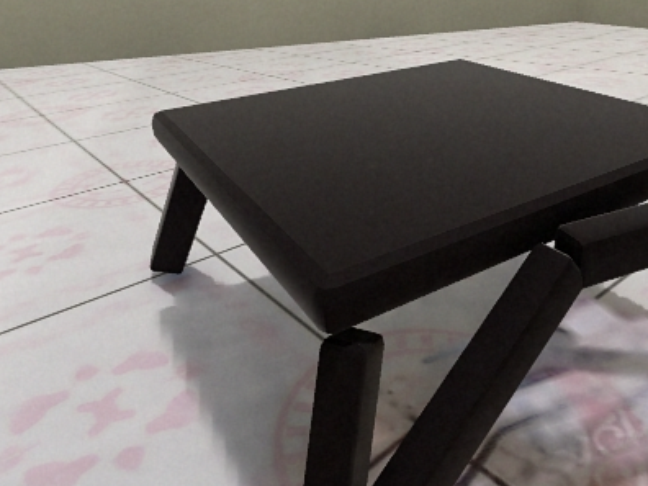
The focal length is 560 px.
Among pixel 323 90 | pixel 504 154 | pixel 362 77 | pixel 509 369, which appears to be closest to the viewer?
pixel 509 369

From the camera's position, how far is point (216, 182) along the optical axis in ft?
0.976

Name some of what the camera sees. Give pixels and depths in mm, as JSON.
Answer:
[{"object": "black stool", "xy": [432, 143], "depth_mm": 321}]

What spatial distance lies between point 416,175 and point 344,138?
72 mm

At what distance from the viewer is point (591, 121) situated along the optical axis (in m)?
0.336

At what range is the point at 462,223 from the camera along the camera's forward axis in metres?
0.235

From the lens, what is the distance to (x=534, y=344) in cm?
23.5

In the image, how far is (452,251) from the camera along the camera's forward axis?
0.744 feet

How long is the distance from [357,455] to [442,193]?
0.118 metres

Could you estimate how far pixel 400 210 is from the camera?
250 millimetres

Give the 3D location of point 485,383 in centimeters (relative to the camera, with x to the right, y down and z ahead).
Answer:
(6.7, 5.5, 22.9)

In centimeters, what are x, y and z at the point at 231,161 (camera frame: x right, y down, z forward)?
(-5.0, -4.8, 31.5)

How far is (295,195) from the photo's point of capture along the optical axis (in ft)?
0.889

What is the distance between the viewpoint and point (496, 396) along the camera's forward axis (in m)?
0.235

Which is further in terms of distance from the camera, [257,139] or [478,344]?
[257,139]

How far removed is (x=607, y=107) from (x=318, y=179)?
0.727ft

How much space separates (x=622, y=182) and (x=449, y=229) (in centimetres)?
10.8

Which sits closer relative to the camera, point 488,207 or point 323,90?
point 488,207
